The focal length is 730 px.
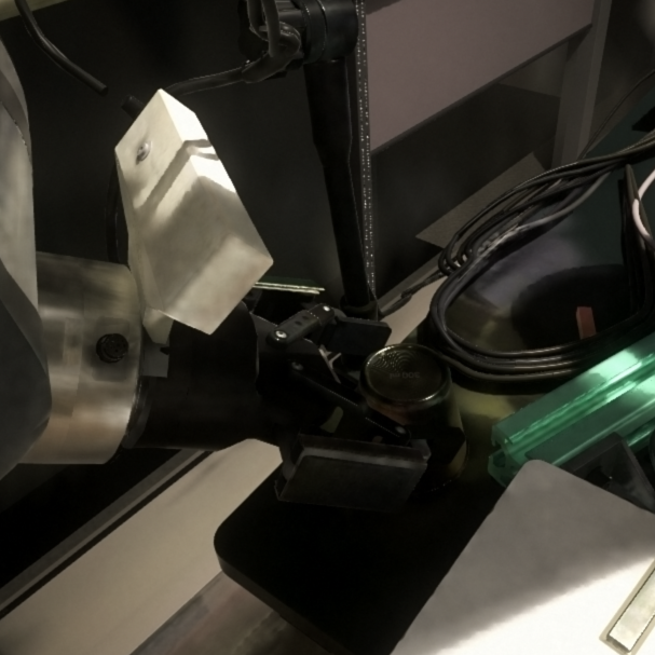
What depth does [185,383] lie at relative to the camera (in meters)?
0.301

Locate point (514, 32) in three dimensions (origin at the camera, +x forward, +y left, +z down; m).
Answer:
(1.617, -0.412, -0.650)

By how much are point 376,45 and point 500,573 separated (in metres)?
1.152

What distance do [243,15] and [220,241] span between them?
0.172 m

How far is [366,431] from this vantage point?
0.341m

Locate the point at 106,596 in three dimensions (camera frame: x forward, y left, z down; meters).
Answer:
(1.204, 0.366, 0.444)

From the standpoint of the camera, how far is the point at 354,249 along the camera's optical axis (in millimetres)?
428

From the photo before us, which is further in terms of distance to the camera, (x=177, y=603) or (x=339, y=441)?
(x=177, y=603)

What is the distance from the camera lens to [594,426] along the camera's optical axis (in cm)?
37.2

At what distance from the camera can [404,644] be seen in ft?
0.947

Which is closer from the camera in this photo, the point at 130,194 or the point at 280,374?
the point at 130,194

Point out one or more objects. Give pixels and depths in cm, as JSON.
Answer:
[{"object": "cords", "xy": [602, 173], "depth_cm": 63.9}, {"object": "bar magnet", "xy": [619, 631], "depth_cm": 28.0}]

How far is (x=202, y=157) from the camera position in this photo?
11.37 inches

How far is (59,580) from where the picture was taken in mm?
1234

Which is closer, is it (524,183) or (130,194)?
(130,194)

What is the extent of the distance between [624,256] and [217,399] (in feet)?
1.242

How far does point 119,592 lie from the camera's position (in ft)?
3.959

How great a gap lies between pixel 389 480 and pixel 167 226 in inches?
5.68
